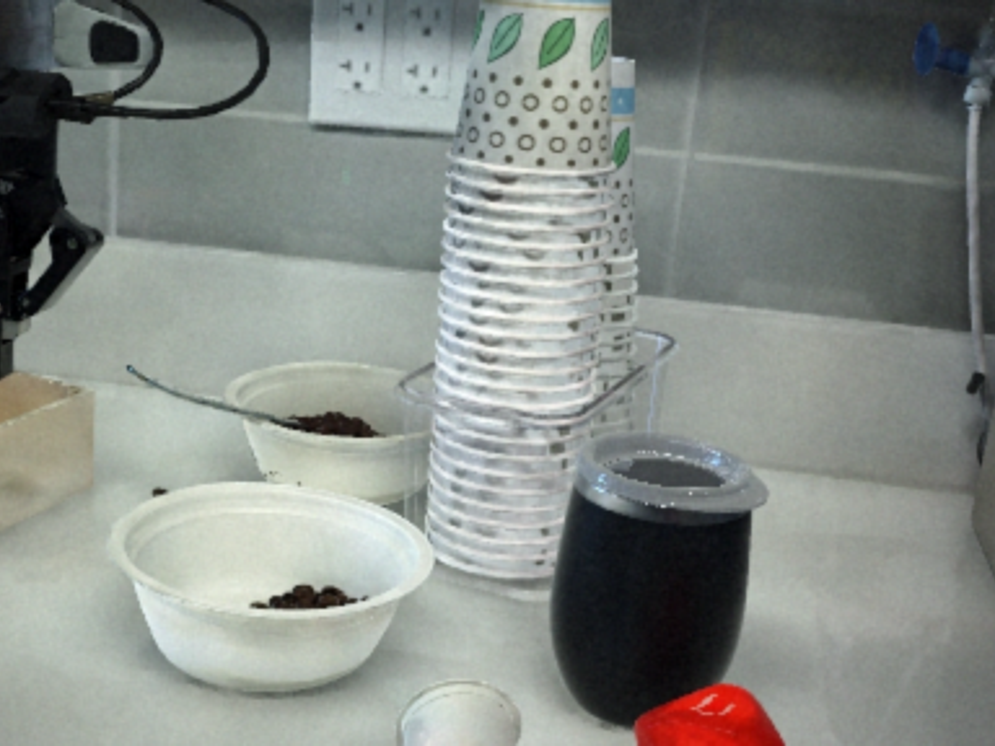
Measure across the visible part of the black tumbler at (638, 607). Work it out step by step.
Physical size ≈ 8.5 cm
Edge pixels: (551, 587), (740, 631)
Apparent size = √((740 - 551)² + (631 - 587)²) = 194 px
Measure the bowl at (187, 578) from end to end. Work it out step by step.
Physical size ≈ 12.7 cm
Edge pixels: (134, 586), (417, 586)
Apparent size = 417 - 134 = 283 px
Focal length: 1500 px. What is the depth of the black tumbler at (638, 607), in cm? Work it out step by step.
Distance from the camera = focal length × physical size / apparent size = 1500 × 8.5 / 194 = 65.7 cm
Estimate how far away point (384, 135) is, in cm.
103.6
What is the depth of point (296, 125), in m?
1.047
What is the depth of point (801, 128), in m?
0.977
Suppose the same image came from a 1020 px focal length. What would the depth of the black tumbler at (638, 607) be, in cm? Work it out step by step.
Distance from the camera = focal length × physical size / apparent size = 1020 × 8.5 / 194 = 44.7 cm
